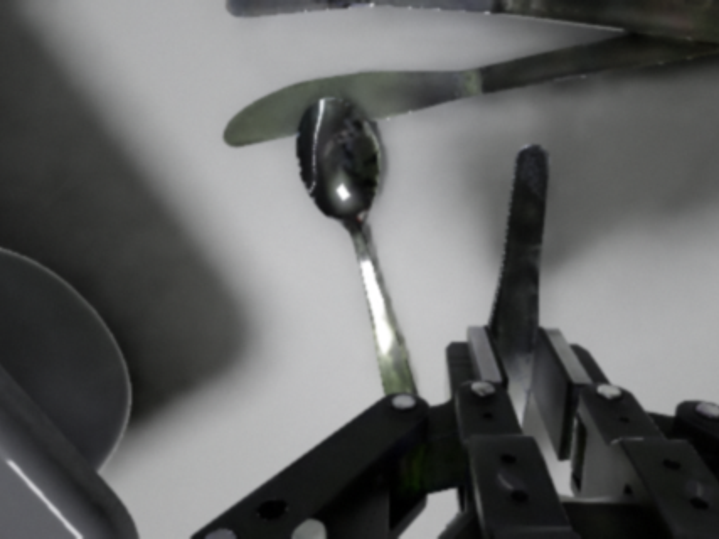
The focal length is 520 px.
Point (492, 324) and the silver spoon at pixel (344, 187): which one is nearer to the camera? Point (492, 324).
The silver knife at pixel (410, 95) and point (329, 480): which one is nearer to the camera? Point (329, 480).
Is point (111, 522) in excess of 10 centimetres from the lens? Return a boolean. True
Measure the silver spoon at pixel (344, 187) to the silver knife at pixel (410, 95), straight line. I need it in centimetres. 4.1 centimetres.
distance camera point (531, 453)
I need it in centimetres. 8.8 centimetres.
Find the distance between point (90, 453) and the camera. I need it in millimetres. 195 millimetres.
